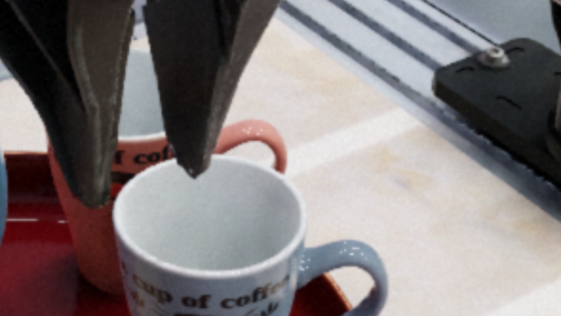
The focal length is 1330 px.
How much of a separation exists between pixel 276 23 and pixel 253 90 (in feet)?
0.242

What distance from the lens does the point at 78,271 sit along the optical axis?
57.7cm

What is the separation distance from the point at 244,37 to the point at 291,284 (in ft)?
0.391

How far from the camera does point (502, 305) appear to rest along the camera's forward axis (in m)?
0.574

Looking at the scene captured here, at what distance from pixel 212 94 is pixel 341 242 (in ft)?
0.365

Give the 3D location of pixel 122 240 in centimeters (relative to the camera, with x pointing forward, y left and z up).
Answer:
(45.5, 5.4, -2.8)

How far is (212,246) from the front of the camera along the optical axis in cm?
51.4

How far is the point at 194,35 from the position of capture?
0.393 metres

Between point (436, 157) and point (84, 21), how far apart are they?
352mm

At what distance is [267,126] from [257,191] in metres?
0.054

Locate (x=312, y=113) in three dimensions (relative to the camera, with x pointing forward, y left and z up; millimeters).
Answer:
(693, -17, 23)

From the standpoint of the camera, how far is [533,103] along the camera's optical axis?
66.8 cm

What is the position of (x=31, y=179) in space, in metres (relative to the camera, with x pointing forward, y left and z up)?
(0.607, 0.114, -0.010)

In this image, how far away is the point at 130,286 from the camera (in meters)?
0.466

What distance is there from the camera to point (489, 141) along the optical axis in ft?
2.237

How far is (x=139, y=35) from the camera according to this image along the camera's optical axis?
77.7 cm

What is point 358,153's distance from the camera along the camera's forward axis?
0.664 meters
